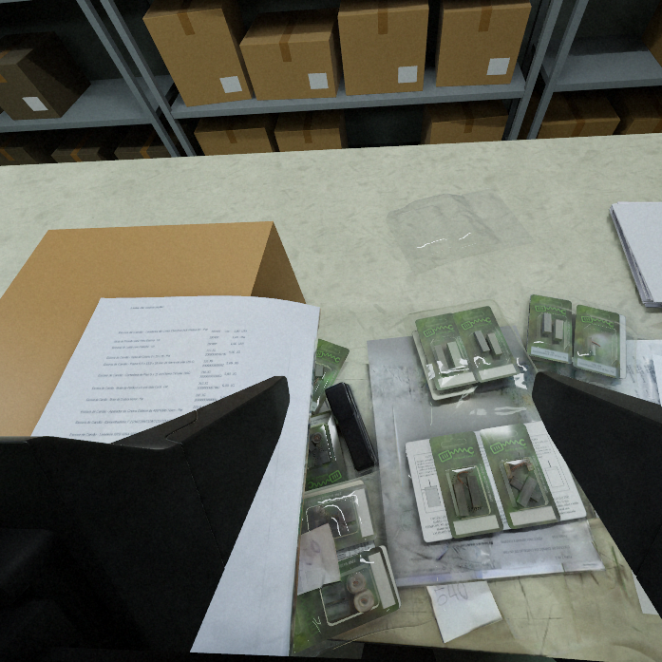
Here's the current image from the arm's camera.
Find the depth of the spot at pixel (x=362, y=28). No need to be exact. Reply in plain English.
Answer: The z-distance from the camera to the spot at pixel (x=362, y=28) is 1.53 m.
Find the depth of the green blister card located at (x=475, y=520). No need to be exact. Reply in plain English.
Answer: The z-distance from the camera to the green blister card located at (x=475, y=520) is 0.28 m.
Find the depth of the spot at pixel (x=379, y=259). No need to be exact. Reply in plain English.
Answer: The z-distance from the camera to the spot at pixel (x=379, y=259) is 0.53 m.
